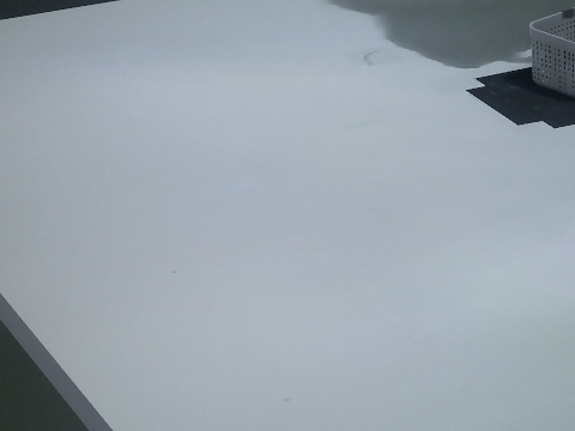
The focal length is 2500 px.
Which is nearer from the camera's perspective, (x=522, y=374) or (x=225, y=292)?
(x=522, y=374)

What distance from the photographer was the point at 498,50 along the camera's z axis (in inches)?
92.69

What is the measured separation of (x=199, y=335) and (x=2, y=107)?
1.629 feet

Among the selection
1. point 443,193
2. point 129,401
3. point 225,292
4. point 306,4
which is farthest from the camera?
point 306,4

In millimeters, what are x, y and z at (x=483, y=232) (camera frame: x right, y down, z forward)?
(156, 14, 1982)

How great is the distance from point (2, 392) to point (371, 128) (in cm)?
126.3

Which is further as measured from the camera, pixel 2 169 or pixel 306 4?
pixel 306 4

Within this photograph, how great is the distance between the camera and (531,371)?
176.7cm

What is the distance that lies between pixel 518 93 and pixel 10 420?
3.964ft

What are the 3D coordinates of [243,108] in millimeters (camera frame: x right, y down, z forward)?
(-39, -96, 2234)

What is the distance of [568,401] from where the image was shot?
1726mm

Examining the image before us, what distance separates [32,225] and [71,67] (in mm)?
355

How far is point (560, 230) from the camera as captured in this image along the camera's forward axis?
1983 millimetres

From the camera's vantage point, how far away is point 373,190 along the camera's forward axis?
6.763ft

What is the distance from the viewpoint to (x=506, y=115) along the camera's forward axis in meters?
2.206

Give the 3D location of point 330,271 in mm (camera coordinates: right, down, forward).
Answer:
(33, 43, 1923)

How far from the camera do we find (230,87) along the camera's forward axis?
89.75 inches

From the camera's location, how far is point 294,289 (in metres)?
1.896

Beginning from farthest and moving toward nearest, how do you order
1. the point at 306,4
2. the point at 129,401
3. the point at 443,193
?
the point at 306,4 → the point at 443,193 → the point at 129,401

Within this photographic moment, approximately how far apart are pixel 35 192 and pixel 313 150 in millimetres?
244

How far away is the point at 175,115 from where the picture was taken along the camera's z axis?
2.221m

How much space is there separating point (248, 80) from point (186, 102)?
0.075 meters
